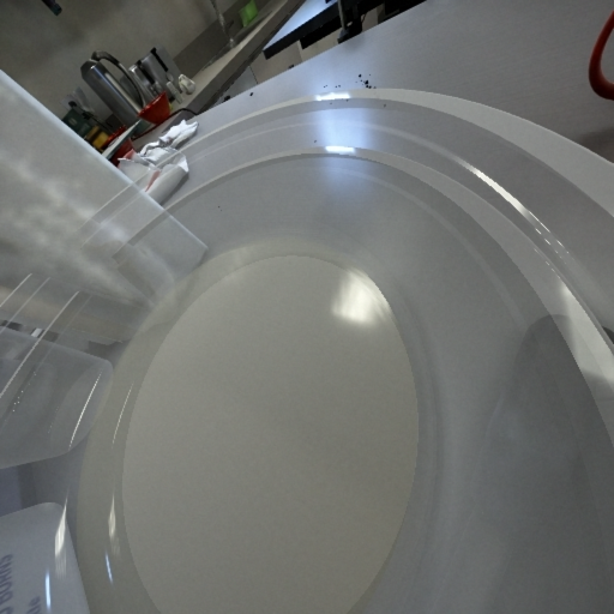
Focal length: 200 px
(1) Estimate the distance that separates the red bowl at (163, 108) and the silver container at (102, 79). Measure in millimeters. Return JSON.
Solution: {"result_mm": 316}
(2) Compute the depth of the red bowl at (163, 108) in camera coordinates. Measure in millimeters. Return JSON.
Solution: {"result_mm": 858}
(3) Which is closer: the red cup at (597, 76), the silver container at (102, 79)? Return JSON.
Solution: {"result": "red cup"}
(4) what is distance of the spot at (1, 294) to the camera
Measure in millimeters. Return JSON.
Solution: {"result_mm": 134}
(5) Using depth, how far is the red cup at (597, 76) from the spot at (1, 294)? Measure in millimeters. Return JSON.
Solution: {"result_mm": 363}
(6) Check the photo: how much farther is the spot at (435, 42) than the spot at (113, 293)? Measure in millimeters. Return JSON.
Solution: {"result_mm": 75}
